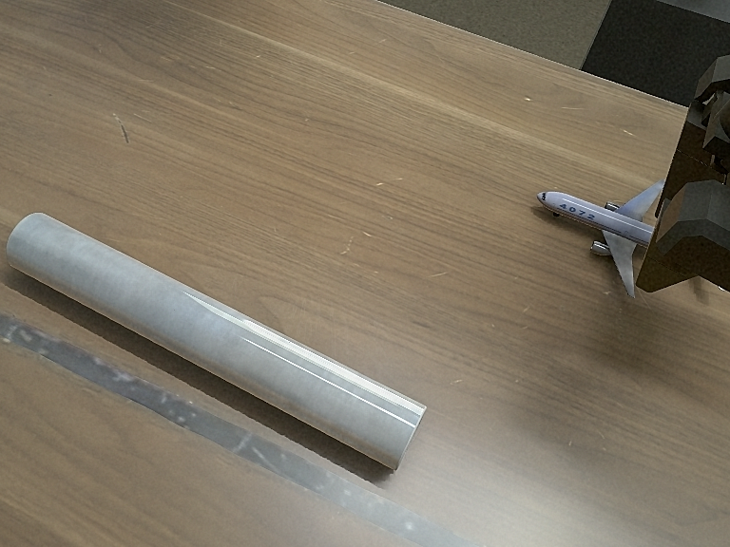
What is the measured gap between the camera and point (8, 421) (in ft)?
1.448

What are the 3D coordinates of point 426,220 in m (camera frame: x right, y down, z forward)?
(0.049, -0.042, 0.566)

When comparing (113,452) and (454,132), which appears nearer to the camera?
(113,452)

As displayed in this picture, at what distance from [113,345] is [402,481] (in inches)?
8.53

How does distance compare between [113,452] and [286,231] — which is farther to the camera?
[286,231]

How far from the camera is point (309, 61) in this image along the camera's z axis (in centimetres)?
65.8

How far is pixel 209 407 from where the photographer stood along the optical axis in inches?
18.13

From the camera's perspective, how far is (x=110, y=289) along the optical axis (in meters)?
0.456

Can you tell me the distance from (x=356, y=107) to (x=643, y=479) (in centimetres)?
37.5

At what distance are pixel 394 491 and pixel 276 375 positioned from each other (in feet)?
0.343

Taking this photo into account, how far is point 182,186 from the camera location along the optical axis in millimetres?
561

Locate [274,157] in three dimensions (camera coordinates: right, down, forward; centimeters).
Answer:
(-7.7, -9.8, 58.8)

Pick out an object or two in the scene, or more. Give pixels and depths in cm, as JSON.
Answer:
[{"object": "long pale grey cylinder", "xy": [220, 320], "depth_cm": 44.8}]

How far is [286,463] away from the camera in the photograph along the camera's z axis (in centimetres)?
44.5

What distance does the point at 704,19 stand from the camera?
0.758 metres

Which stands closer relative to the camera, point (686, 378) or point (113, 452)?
point (113, 452)

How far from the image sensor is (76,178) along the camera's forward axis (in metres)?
0.556

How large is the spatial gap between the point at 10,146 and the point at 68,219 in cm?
9.7
